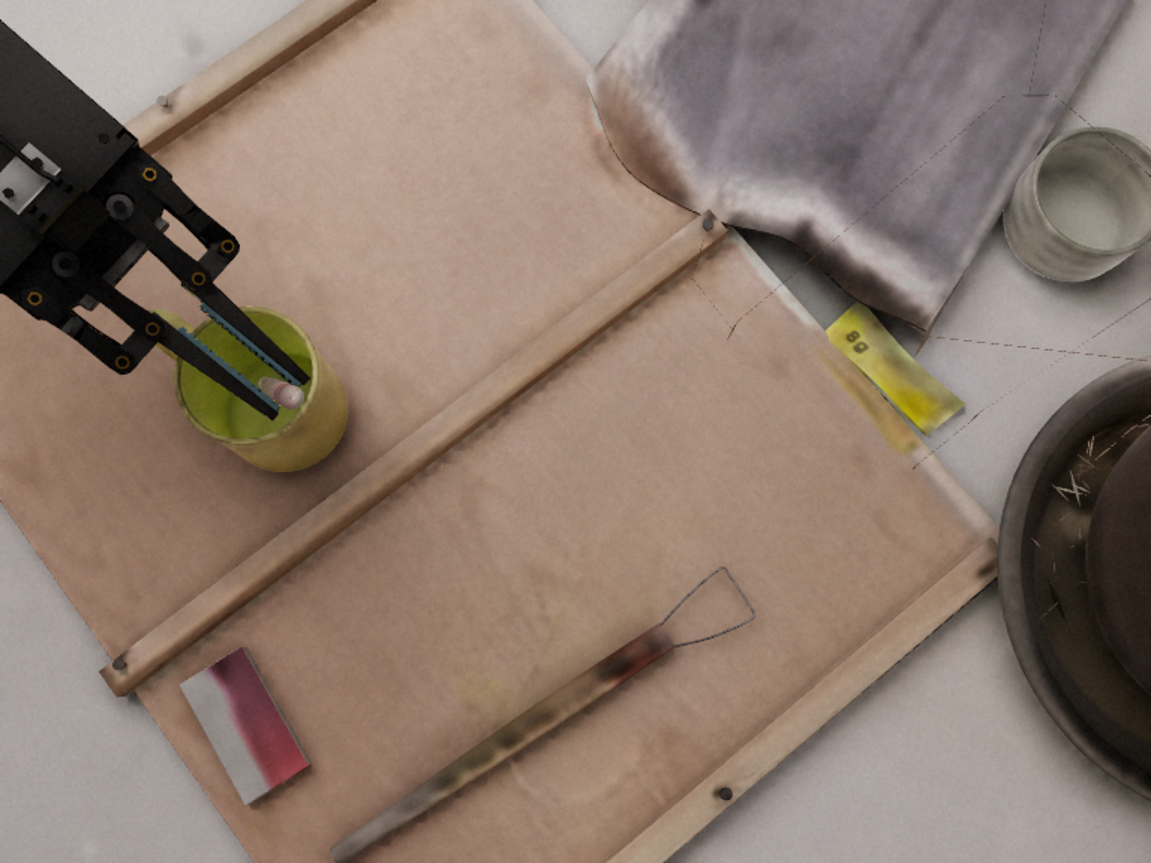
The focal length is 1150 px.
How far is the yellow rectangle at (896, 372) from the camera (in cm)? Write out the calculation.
Actual size: about 9.1 cm
Edges: (841, 317), (945, 420)
Apparent size = sqrt((945 - 841)^2 + (420 - 317)^2) = 146 px
Depth = focal length * actual size / apparent size = 1150 * 9.1 / 146 = 71.7 cm
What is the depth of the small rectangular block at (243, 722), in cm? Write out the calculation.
Actual size: about 8.0 cm
Edges: (211, 665), (279, 784)
Apparent size = sqrt((279 - 211)^2 + (784 - 665)^2) = 137 px
Depth = focal length * actual size / apparent size = 1150 * 8.0 / 137 = 67.2 cm
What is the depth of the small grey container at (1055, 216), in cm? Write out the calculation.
Actual size: about 9.3 cm
Edges: (1076, 128), (1076, 281)
Apparent size = 281 - 128 = 153 px
Depth = focal length * actual size / apparent size = 1150 * 9.3 / 153 = 69.9 cm
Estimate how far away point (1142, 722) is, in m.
0.684
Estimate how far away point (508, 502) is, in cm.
71.1
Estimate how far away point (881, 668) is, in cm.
67.6
